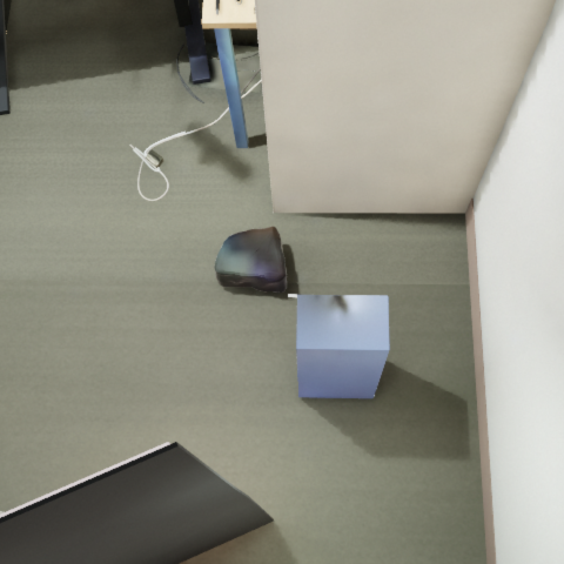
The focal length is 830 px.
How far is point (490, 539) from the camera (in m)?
2.45
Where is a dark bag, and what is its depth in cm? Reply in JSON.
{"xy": [262, 266], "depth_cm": 271.5}
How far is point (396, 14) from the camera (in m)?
1.93
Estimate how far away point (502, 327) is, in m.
2.35
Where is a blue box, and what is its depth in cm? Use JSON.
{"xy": [337, 327], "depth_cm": 218.5}
